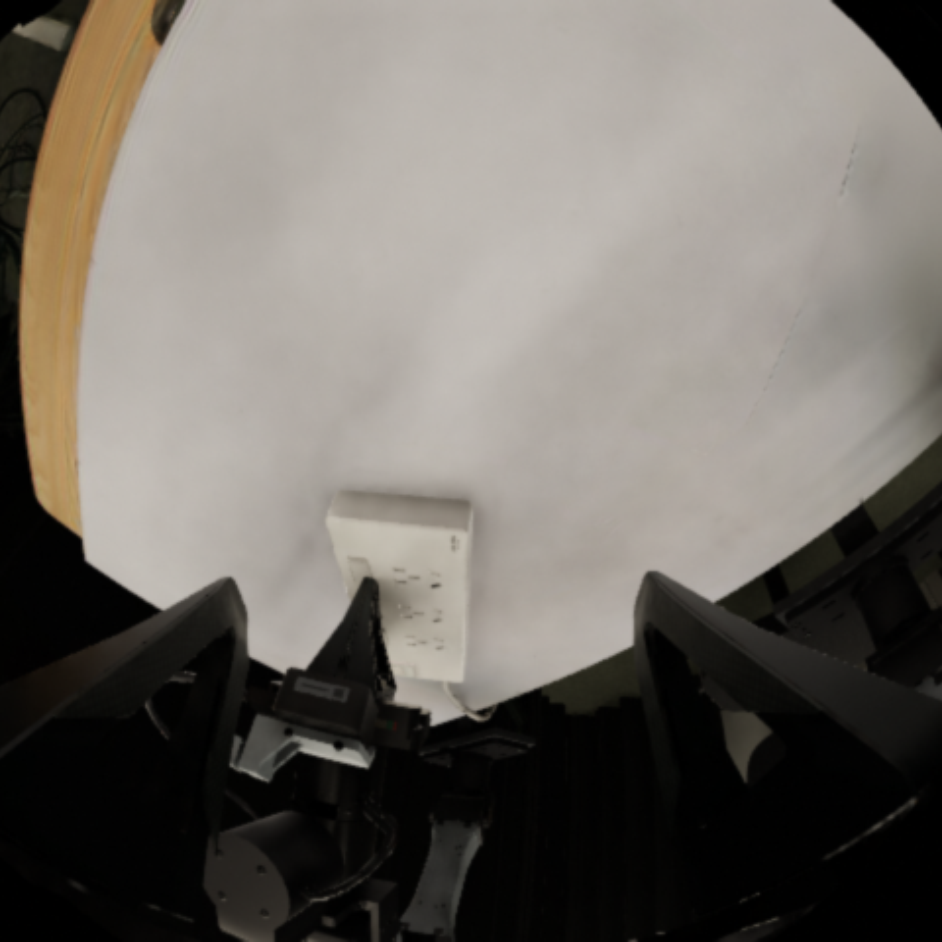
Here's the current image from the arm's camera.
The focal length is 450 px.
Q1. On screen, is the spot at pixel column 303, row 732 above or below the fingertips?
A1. In the shot, the spot at pixel column 303, row 732 is below the fingertips.

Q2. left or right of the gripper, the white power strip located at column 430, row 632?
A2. The white power strip located at column 430, row 632? left.

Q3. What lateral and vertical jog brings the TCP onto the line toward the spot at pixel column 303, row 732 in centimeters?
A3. Go 6.3 centimetres to the left and 11.0 centimetres down.

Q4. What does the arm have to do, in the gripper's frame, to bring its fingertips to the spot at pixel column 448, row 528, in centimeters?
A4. In the end effector's own frame, reaching the spot at pixel column 448, row 528 takes a move of 0.4 centimetres to the right, 7.6 centimetres down and 13.7 centimetres forward.

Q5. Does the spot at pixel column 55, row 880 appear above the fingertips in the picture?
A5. No.

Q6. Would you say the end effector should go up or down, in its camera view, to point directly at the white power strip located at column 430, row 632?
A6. Down, in its own frame.

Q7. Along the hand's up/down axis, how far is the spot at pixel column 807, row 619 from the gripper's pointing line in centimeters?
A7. I'd say 19.5 centimetres down.

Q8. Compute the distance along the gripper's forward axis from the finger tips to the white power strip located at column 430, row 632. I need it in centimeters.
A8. It's 16.2 centimetres.

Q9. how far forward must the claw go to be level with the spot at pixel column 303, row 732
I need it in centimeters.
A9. 2.4 centimetres ahead.

